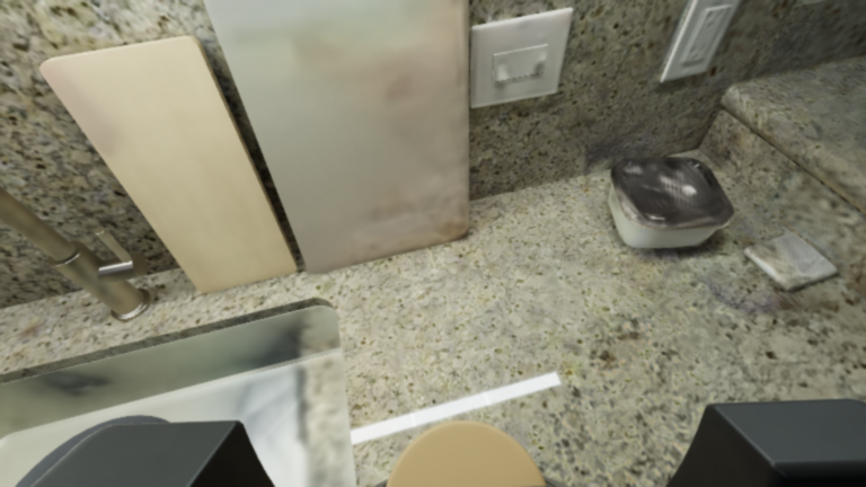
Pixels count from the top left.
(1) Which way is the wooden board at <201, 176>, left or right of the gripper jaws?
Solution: Left
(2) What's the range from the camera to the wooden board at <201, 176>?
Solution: 17.4 inches
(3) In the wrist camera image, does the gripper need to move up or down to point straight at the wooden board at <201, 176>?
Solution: Up
